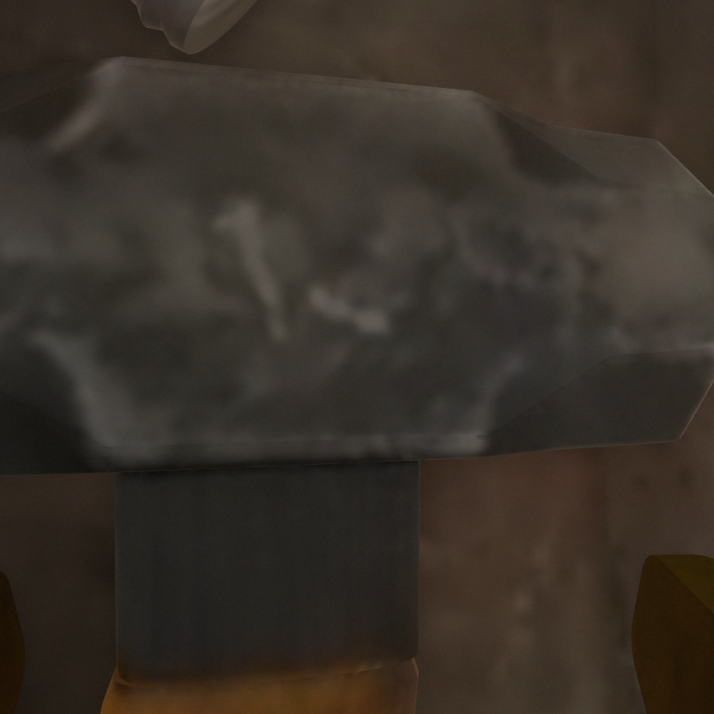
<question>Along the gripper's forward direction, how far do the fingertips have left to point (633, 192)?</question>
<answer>~21 millimetres</answer>
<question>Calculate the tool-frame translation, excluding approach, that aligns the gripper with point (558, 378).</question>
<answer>23 millimetres to the right, 23 millimetres up</answer>
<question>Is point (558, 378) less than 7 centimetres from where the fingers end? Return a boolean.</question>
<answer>True</answer>
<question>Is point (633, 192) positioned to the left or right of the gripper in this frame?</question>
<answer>Right</answer>
